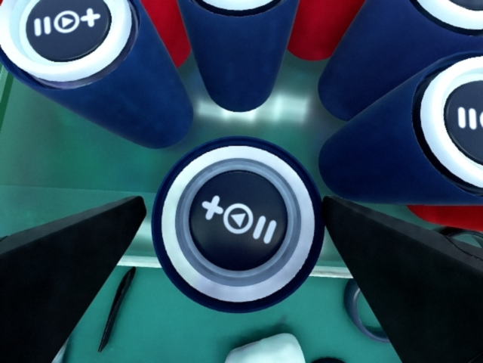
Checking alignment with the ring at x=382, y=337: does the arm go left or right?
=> right
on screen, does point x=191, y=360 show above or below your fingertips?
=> below
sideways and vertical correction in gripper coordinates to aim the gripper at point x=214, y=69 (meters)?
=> left 0.018 m / up 0.074 m
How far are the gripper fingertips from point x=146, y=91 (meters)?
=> 0.098 m
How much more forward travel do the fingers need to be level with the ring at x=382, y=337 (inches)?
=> 0.9 in
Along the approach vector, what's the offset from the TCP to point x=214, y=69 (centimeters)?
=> 8.7 cm
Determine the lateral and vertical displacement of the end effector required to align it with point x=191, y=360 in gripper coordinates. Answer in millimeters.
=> left 56 mm / down 227 mm
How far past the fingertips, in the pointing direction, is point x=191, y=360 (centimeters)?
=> 1.7 cm
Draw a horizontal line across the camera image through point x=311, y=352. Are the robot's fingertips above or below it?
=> above
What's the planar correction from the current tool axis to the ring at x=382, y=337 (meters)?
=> right 0.161 m / down 0.187 m
